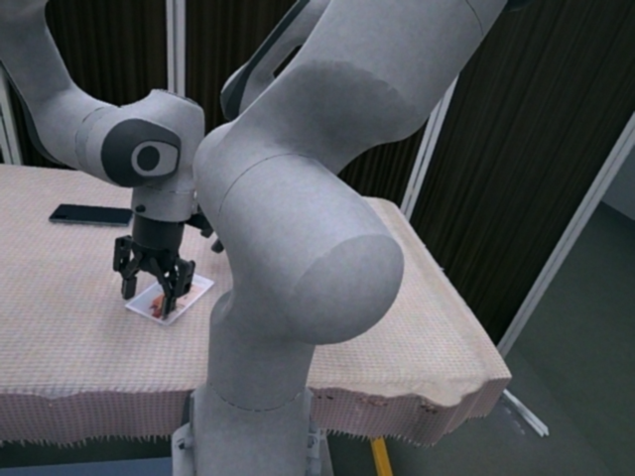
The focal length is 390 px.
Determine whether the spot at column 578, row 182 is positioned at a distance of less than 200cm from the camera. yes
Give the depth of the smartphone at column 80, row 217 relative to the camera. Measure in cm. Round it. 87cm
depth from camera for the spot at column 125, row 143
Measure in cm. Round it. 46cm
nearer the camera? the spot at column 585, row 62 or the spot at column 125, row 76 the spot at column 585, row 62
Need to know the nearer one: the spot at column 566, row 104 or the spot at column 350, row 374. the spot at column 350, row 374
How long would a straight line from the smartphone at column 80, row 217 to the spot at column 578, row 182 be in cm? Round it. 135cm
